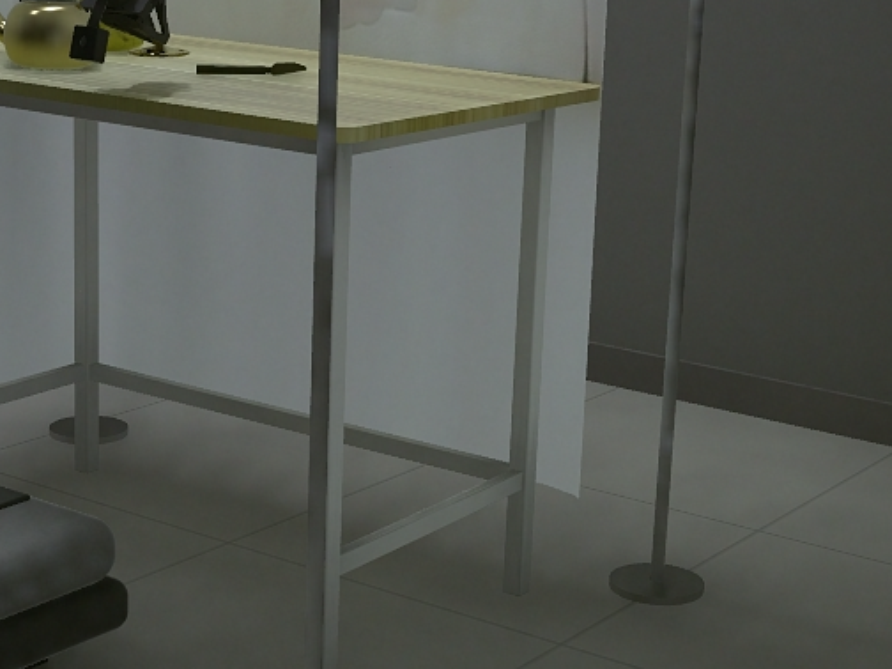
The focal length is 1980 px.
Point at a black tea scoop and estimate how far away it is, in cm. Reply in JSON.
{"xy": [218, 69], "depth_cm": 265.3}
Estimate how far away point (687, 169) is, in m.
2.763
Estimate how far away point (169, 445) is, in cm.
349.2
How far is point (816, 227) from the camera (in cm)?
368.3
